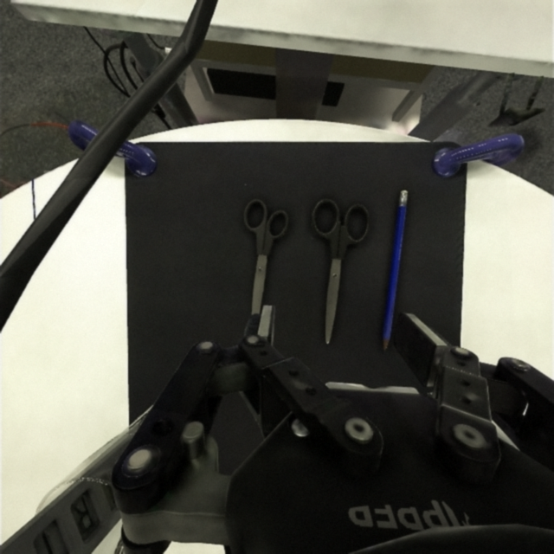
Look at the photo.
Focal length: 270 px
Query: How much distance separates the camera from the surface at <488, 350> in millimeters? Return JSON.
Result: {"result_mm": 295}
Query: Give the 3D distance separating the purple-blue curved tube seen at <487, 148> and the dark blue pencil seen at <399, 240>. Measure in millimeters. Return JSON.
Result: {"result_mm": 117}
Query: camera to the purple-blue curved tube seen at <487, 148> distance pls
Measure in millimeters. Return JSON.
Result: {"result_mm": 258}
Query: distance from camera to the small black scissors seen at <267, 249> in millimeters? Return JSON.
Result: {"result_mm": 285}
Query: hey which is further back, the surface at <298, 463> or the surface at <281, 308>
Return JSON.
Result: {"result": "surface at <281, 308>"}
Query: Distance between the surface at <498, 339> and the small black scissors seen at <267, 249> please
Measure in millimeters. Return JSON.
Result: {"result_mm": 275}
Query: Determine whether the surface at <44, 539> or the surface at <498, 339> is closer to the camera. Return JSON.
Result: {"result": "surface at <44, 539>"}
